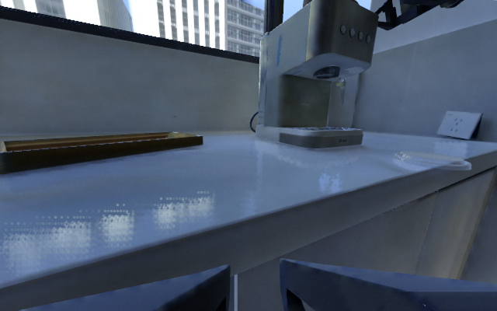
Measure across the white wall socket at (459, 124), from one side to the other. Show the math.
True size ≈ 8.7 cm
Edge pixels: (457, 137), (461, 112)
Size in pixels = √((461 − 457)² + (137 − 112)²) = 25 px
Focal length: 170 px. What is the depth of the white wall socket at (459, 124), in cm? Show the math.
Depth = focal length × true size / size in pixels = 170 × 8.7 / 25 = 59.2 cm
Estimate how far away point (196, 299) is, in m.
0.037
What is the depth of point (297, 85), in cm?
43.2
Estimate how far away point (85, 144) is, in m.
0.337
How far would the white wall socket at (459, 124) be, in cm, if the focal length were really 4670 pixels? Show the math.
Depth = focal length × true size / size in pixels = 4670 × 8.7 / 25 = 1625.2 cm
